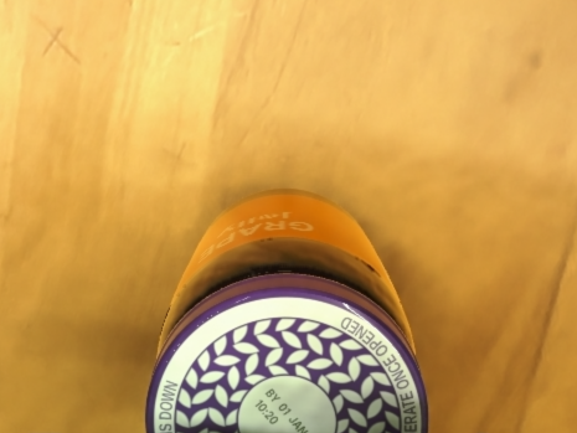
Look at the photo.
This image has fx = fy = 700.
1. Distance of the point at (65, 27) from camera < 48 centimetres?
yes
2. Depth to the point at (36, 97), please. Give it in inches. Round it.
11 inches
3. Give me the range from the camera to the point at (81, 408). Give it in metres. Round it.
0.30 metres
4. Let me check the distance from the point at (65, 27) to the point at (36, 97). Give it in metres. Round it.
0.03 metres
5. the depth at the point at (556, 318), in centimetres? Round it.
30 centimetres
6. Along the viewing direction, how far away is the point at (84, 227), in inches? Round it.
11 inches
